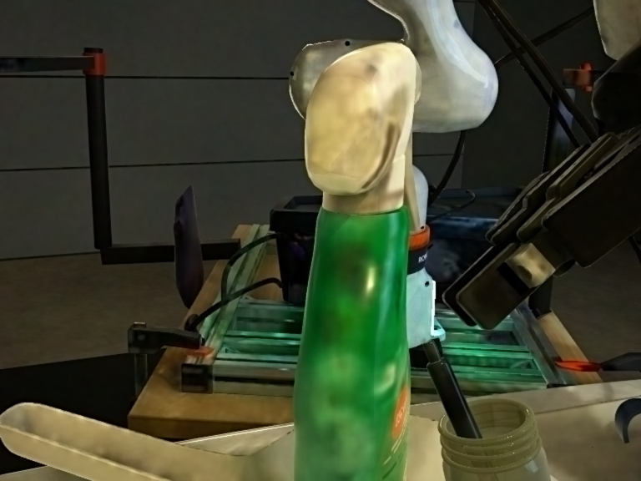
Input: In this picture, how far from the camera is the green spray bottle at (361, 316)?
A) 11 inches
B) 6 inches
C) 3 inches
Output: A
Input: How far apart are point (410, 56) and the green spray bottle at (361, 316) in real space, point to point?
A) 4 inches
B) 6 inches
Output: A
Input: What's the camera's distance to the black pen at (457, 409)?
A) 13 inches
B) 50 inches
C) 25 inches
D) 7 inches
Output: A
Input: Checking: how far is point (295, 403) from my camera right now?
A) 11 inches
B) 33 inches
C) 19 inches
D) 57 inches
Output: A
Input: What's the length of the vector from point (297, 450) to the black pen at (457, 409)?
A) 3 inches
B) 2 inches
Output: A
Input: How far from point (482, 205) is point (400, 87)?
A) 40 inches
B) 9 inches
C) 19 inches
Output: A
Input: how far away is point (192, 430) from point (440, 47)
A) 47 inches
B) 21 inches
Output: B
